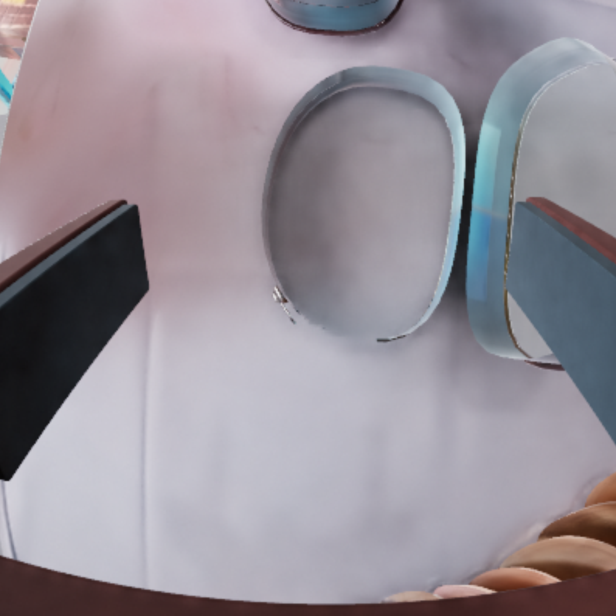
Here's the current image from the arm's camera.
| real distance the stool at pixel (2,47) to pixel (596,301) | 92.0 cm |
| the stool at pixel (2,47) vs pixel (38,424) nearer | pixel (38,424) |
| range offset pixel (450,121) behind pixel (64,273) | 20.8 cm |
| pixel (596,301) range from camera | 6.0 cm |
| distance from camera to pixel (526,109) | 24.9 cm |
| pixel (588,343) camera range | 6.2 cm |
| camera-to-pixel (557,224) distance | 7.6 cm |
